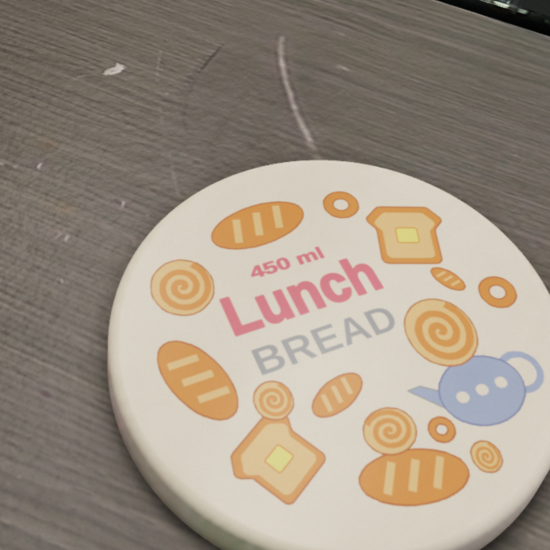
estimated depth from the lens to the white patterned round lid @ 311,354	20 cm
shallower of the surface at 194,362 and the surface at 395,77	The surface at 194,362
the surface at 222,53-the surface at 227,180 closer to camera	The surface at 227,180
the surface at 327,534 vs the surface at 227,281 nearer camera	The surface at 327,534
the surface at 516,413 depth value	20 cm
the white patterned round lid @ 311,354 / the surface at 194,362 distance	3 cm
